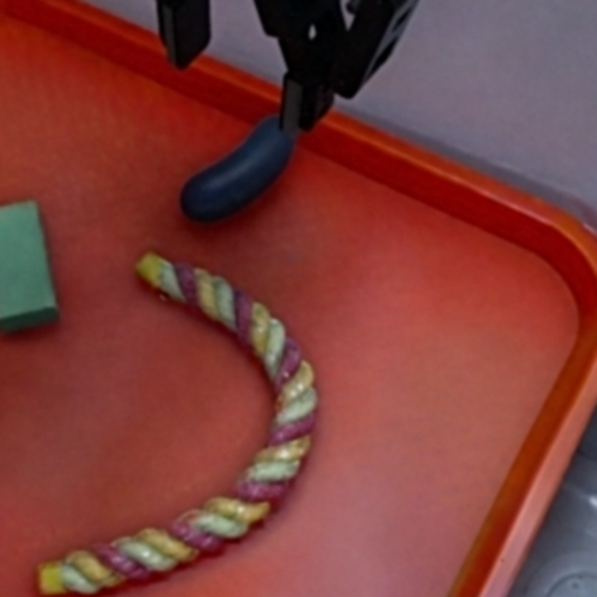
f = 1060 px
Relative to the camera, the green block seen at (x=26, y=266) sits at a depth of 0.478 m.
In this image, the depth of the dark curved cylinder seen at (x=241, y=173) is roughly 0.494 m.
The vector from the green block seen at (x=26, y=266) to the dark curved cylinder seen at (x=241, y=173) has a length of 0.109 m.
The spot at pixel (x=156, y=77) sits 0.551 m from the camera.
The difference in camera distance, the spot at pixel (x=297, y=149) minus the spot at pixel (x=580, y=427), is 0.082 m.
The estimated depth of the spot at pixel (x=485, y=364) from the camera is 0.480 m.
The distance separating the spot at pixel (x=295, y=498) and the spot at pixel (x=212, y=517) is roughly 0.040 m.
